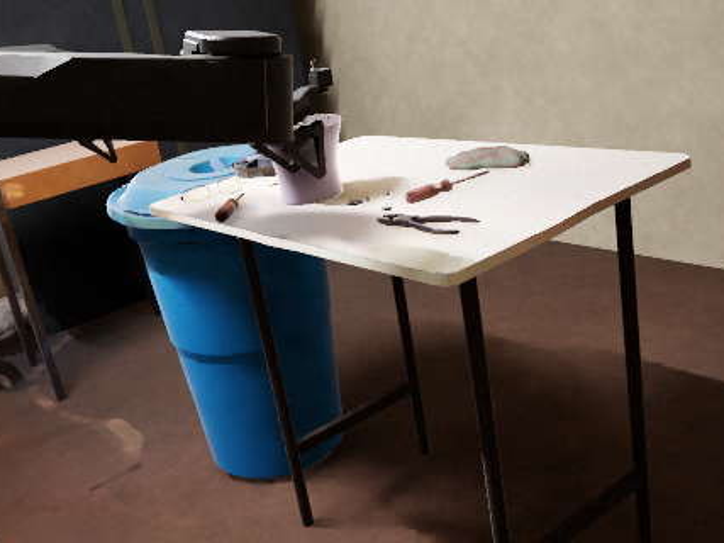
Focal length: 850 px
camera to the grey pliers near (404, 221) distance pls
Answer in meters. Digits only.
1.32
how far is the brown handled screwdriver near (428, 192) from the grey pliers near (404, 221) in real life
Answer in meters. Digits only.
0.15
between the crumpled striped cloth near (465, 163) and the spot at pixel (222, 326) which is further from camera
spot at pixel (222, 326)
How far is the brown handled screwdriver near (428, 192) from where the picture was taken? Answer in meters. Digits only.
1.45
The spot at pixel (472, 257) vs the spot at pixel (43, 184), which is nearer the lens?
spot at pixel (472, 257)
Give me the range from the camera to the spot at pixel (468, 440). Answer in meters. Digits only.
2.29
